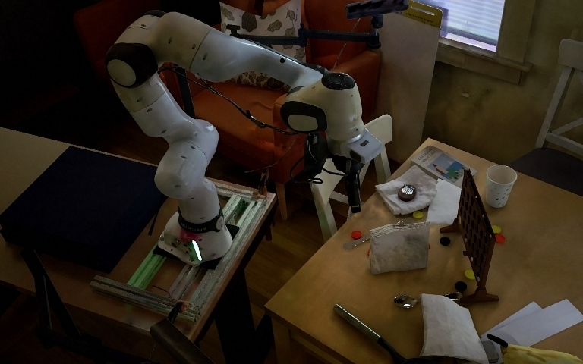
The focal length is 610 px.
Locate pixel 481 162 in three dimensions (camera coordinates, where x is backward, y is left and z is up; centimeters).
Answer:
(-205.6, -63.9, 6.5)

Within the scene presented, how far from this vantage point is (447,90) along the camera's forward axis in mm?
2914

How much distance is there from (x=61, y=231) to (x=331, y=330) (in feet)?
2.714

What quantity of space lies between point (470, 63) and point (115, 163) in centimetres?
162.5

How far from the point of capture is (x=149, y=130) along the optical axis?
1.497 meters

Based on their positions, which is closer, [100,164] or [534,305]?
[534,305]

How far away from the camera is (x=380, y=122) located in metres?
1.993

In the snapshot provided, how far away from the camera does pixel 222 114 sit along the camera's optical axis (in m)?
2.870

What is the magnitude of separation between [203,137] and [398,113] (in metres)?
1.611

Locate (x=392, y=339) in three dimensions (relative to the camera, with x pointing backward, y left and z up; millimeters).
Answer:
(-1571, -258, -404)

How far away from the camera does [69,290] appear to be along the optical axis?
1787mm

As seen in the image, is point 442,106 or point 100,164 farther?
point 442,106

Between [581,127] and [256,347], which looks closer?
[256,347]

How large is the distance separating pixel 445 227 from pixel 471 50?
1.146 meters

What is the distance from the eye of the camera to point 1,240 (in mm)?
1952

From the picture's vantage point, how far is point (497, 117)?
111.07 inches

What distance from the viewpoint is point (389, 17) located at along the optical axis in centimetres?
278.8
